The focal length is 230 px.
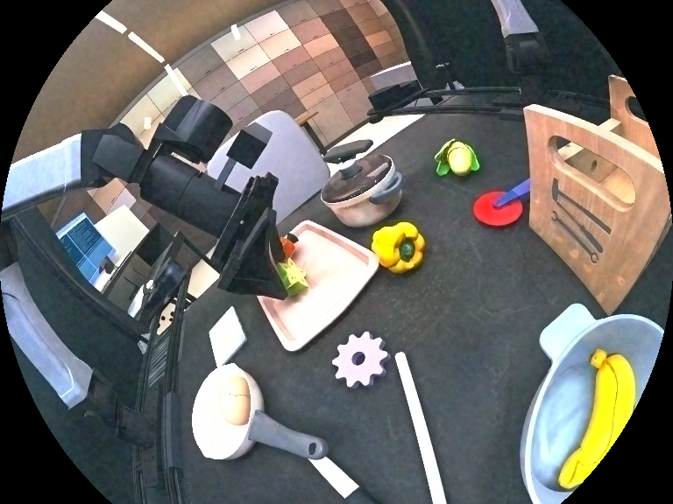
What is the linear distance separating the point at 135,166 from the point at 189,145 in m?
0.060

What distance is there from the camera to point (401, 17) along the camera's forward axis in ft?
1.661

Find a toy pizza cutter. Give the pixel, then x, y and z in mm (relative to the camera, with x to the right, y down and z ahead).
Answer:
(499, 206), at (176, -50, 206)

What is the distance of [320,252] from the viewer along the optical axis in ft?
1.121

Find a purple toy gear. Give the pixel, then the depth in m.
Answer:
[370,368], 0.177 m

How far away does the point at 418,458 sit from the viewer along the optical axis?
0.369 feet

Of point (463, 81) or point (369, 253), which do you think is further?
point (463, 81)

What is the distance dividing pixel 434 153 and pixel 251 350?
43.5 centimetres

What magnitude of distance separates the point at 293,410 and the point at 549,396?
0.222 metres

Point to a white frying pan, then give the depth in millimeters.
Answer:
(208, 414), 218 millimeters

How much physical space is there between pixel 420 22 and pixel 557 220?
688 millimetres

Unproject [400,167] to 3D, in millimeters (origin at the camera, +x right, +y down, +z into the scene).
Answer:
(118, -154, 395)

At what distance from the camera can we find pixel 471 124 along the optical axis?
377 mm

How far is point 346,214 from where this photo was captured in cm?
31.1

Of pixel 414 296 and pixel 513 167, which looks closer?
pixel 414 296

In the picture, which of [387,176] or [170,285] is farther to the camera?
[170,285]

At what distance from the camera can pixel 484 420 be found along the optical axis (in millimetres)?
109

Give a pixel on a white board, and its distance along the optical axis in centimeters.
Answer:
(233,333), 31.6 centimeters

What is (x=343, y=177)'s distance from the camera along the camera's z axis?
317 millimetres

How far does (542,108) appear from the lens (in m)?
0.095

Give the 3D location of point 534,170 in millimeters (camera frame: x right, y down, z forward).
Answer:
(165, -69, 137)
